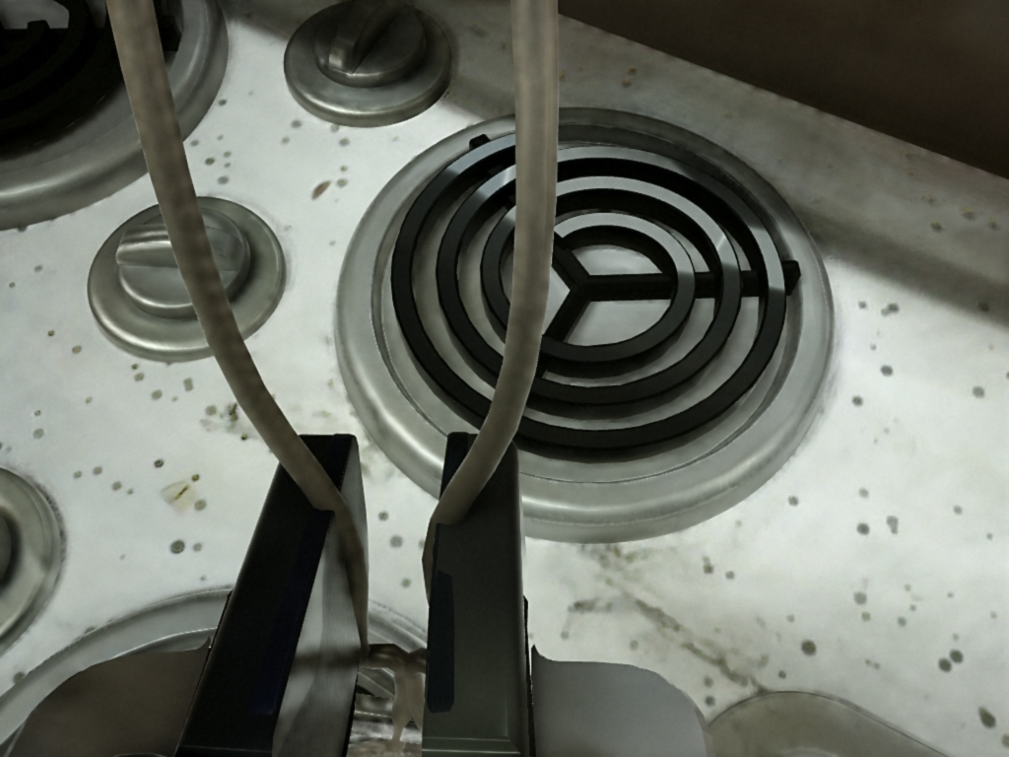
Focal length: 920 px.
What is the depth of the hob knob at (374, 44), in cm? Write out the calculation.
Actual size ≈ 3.6 cm
Edge pixels: (311, 44), (425, 44)
Apparent size = 425 - 311 = 114 px
Depth = focal length · actual size / apparent size = 920 · 3.6 / 114 = 29.1 cm
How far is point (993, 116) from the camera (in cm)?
26.6
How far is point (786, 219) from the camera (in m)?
0.26
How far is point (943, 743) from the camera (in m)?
0.20
